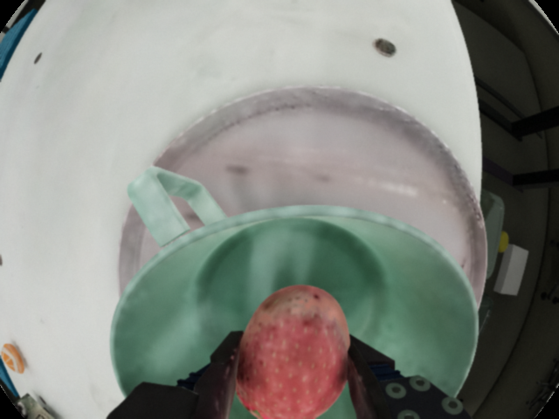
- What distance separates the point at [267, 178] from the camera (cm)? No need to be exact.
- Around 13 centimetres.
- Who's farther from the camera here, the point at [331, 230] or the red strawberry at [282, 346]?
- I think the point at [331, 230].
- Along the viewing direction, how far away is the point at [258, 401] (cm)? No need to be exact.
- It's roughly 6 centimetres from the lens.
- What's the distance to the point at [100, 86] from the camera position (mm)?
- It's about 138 millimetres away.
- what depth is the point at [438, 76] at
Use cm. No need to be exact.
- Roughly 14 centimetres from the viewpoint.
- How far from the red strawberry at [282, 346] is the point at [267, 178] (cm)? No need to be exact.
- Around 9 centimetres.
